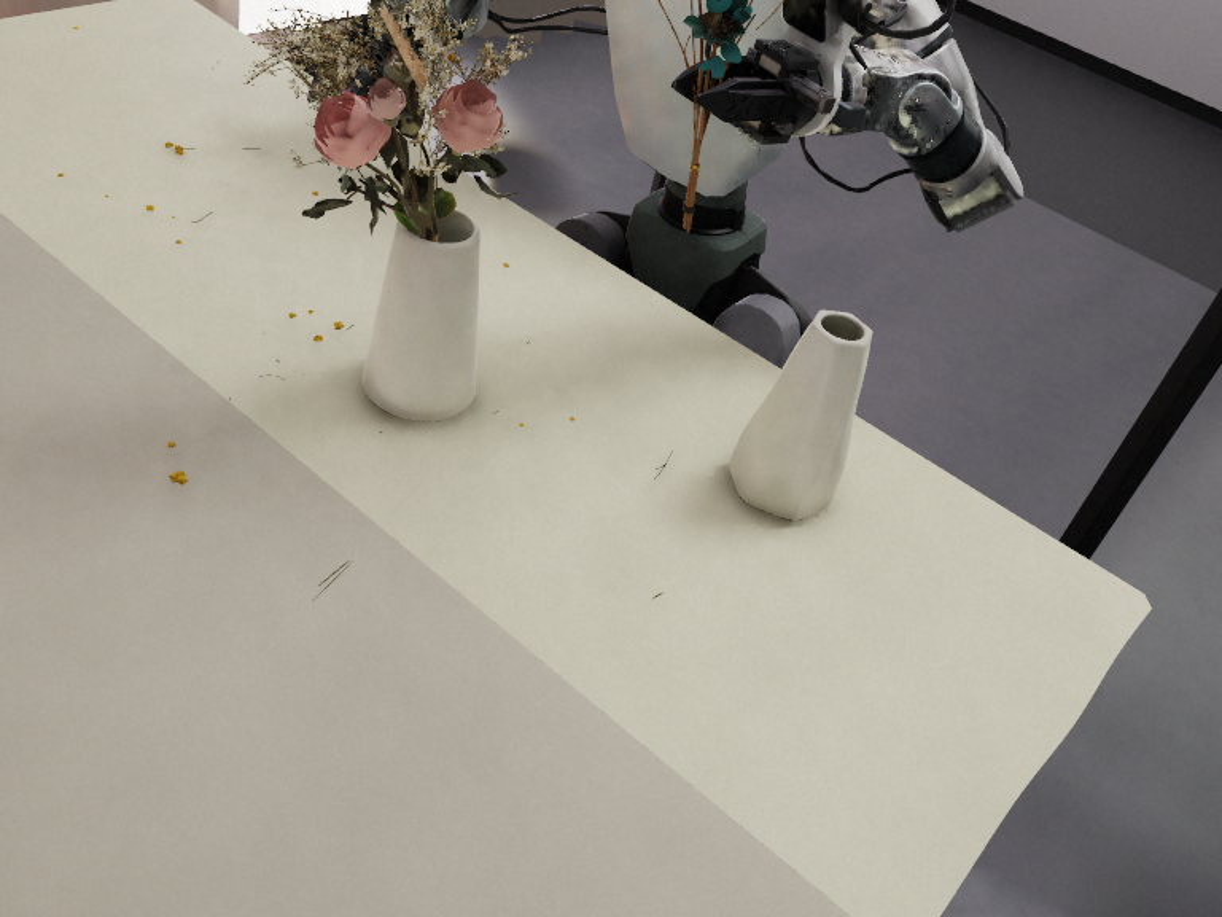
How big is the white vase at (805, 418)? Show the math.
Real size ≈ 15.2 cm
Endpoints: (767, 514), (847, 313)
Apparent size = √((847 − 767)² + (514 − 313)²) = 216 px
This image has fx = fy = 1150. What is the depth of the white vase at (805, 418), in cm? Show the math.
Distance = focal length × real size ÷ apparent size = 1150 × 15.2 ÷ 216 = 80.9 cm
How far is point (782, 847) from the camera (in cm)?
61.8
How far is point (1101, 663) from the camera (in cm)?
77.9
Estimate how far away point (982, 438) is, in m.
2.356
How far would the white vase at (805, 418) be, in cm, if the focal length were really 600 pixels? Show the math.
Distance = focal length × real size ÷ apparent size = 600 × 15.2 ÷ 216 = 42.2 cm
